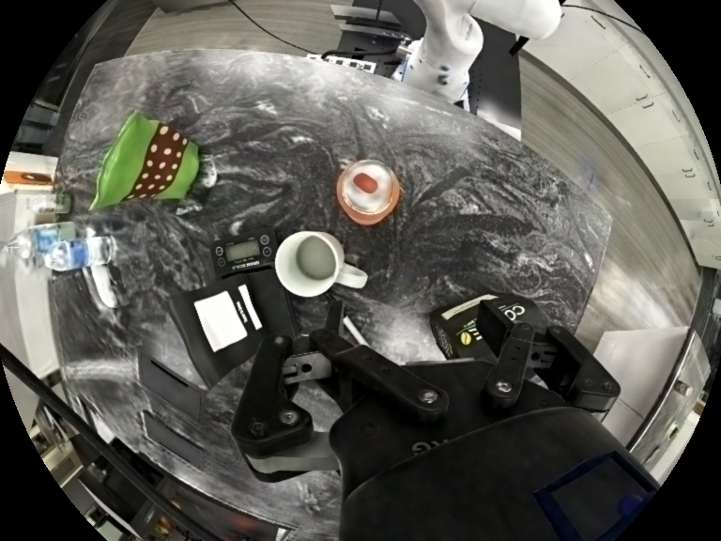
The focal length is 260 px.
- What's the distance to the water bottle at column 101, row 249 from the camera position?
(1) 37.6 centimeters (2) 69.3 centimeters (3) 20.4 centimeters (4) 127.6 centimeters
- (1)
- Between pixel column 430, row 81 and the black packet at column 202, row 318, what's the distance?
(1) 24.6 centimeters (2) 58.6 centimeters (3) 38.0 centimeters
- (2)
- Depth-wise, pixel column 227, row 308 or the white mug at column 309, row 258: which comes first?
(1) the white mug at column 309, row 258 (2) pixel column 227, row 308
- (2)
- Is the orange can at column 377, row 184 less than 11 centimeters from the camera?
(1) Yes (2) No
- (2)
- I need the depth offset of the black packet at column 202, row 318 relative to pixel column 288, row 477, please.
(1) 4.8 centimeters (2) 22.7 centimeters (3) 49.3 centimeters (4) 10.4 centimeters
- (2)
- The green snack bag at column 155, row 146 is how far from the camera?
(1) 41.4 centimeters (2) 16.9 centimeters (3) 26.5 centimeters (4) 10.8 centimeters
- (3)
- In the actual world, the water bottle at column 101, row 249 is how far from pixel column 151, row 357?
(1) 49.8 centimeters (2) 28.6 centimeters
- (2)
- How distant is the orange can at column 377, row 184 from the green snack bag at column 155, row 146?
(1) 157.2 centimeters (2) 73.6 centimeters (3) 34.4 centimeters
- (3)
